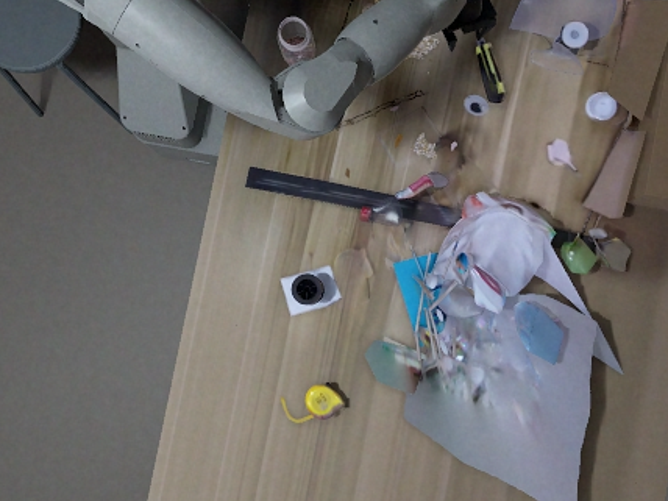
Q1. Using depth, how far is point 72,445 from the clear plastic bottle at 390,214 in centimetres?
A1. 150 cm

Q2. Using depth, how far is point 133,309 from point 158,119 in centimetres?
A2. 70 cm

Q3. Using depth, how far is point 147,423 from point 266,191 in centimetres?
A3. 113 cm

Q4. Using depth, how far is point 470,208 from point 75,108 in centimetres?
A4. 158 cm

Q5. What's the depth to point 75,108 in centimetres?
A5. 226 cm

